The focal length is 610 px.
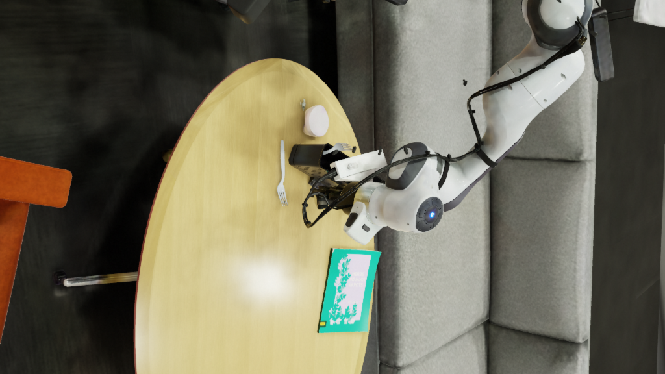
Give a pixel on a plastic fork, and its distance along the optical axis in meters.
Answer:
[279, 191], 1.511 meters

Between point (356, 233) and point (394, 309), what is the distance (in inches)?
36.86

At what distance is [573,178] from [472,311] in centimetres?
65.1

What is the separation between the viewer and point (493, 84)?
1.126m

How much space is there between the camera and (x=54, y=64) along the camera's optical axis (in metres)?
1.635

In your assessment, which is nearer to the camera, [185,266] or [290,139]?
[185,266]

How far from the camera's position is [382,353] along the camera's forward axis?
218.1cm

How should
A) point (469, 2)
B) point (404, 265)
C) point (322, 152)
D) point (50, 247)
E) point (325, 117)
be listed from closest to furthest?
point (322, 152) < point (325, 117) < point (50, 247) < point (404, 265) < point (469, 2)

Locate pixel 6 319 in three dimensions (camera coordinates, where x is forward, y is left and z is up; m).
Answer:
(1.604, 0.851, -0.345)

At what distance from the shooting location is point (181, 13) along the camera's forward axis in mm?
1890

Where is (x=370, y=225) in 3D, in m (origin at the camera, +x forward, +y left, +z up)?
(1.263, -0.078, -0.080)

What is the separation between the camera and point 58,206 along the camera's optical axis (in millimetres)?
1067

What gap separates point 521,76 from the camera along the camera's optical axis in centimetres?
106.1

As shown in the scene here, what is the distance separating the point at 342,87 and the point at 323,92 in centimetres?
58.3

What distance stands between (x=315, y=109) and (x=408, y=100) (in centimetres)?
59.9

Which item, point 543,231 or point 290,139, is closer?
point 290,139

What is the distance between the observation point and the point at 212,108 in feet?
4.439

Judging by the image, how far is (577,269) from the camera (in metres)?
2.294
